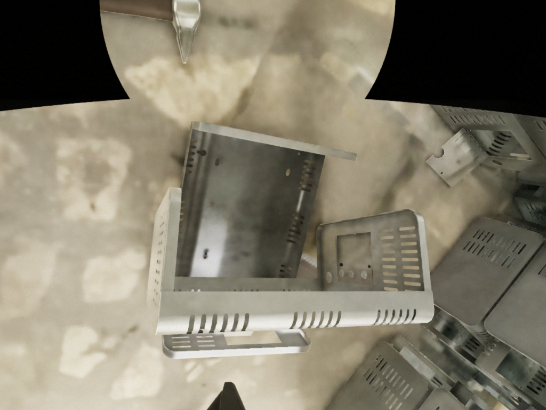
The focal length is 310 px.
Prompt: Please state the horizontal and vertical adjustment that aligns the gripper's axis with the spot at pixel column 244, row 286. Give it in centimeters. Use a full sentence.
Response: To center the spot at pixel column 244, row 286 on the tool axis, the gripper moves 0.2 centimeters right and 7.9 centimeters down.

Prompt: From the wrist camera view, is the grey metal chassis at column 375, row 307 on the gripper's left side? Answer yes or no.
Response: No.

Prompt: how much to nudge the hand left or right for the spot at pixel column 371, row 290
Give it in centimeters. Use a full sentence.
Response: The off-center distance of the spot at pixel column 371, row 290 from the gripper centerline is 15.6 centimeters right.

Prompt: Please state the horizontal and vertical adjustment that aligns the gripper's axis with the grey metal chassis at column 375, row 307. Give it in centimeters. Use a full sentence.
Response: The sideways and vertical offset from the gripper's axis to the grey metal chassis at column 375, row 307 is 11.8 centimeters right and 4.1 centimeters down.

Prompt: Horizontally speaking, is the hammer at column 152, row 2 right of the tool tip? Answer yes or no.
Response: No.

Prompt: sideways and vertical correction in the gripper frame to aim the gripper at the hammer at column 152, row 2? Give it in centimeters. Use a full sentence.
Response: To line the gripper up with the hammer at column 152, row 2 in its own frame, it should move 9.5 centimeters left and 25.9 centimeters up.

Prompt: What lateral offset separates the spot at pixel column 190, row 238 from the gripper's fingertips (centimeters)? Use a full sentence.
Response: Measured sideways from the fingers, the position of the spot at pixel column 190, row 238 is 7.2 centimeters left.

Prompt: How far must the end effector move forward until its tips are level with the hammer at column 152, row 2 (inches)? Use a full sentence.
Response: The axial distance from the jaws to the hammer at column 152, row 2 is 9.3 inches.

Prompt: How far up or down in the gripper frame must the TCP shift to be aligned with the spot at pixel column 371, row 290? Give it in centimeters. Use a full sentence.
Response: The up/down move of the end effector in its own frame that lines it up with the spot at pixel column 371, row 290 is 6.4 centimeters down.

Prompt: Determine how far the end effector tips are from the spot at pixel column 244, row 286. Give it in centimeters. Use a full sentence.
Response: The spot at pixel column 244, row 286 lies roughly 32.6 centimeters from the fingertips.

